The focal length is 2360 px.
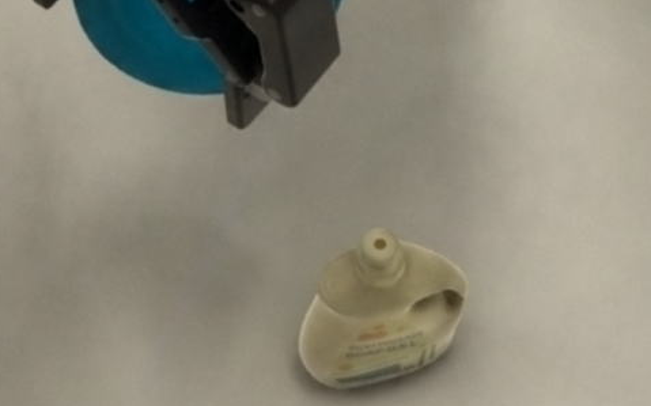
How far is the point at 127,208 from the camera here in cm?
96.1

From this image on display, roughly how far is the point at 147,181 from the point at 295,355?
3.91 inches

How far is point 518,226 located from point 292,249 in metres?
0.09

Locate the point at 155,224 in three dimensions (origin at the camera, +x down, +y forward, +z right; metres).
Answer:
(0.009, 0.957, -0.069)

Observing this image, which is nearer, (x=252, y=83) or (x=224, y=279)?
(x=252, y=83)

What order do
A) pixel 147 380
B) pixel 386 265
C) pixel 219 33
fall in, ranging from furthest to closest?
pixel 147 380
pixel 386 265
pixel 219 33

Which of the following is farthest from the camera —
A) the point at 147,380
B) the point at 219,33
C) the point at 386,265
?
the point at 147,380

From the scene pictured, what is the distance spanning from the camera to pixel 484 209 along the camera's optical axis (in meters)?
0.96

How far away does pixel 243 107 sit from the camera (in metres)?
0.81

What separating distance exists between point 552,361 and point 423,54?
150mm

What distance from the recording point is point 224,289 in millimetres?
943

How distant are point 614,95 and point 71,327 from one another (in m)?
0.25

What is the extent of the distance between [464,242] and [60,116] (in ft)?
0.58

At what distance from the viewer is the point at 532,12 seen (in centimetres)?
100.6

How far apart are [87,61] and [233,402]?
169 millimetres

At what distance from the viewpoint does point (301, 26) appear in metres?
0.75

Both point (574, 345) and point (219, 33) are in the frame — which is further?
point (574, 345)

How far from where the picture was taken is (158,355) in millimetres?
929

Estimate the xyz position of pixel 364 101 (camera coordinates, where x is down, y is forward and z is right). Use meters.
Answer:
(-0.042, 0.985, 0.016)

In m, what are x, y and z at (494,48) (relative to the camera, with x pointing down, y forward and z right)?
(-0.065, 0.997, 0.071)

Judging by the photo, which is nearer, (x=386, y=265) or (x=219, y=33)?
(x=219, y=33)

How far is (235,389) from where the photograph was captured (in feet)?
3.03

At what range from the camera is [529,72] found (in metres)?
0.99
